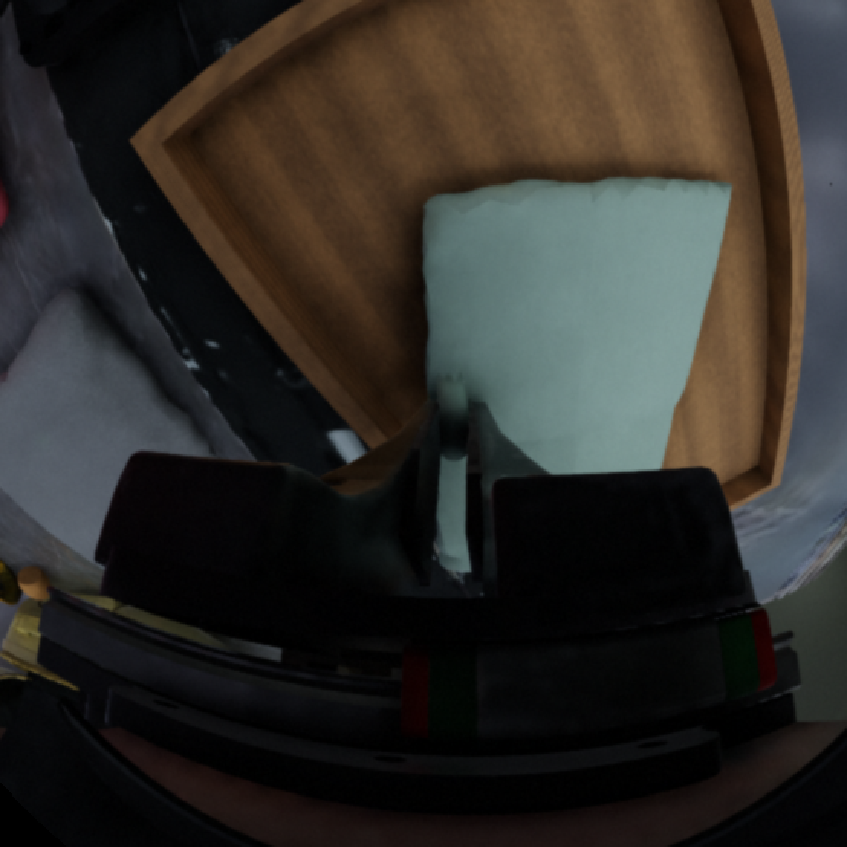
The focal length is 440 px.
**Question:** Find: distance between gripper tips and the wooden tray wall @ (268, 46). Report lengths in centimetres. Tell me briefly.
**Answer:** About 11.7 centimetres.

